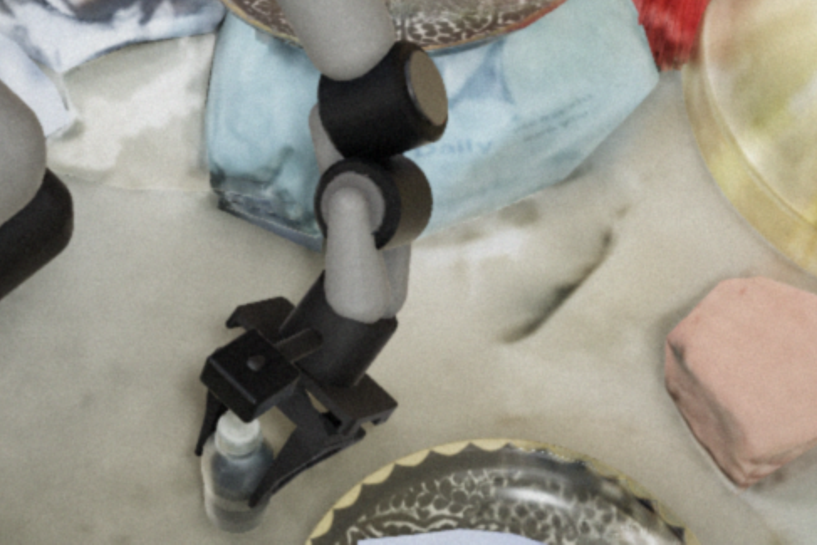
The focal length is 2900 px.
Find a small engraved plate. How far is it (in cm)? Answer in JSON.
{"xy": [574, 502], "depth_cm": 182.1}
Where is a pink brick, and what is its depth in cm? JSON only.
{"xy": [814, 369], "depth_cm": 185.7}
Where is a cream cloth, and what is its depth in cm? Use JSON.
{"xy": [130, 146], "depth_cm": 196.4}
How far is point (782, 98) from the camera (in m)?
1.93
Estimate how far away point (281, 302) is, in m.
1.78
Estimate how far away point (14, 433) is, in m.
1.85
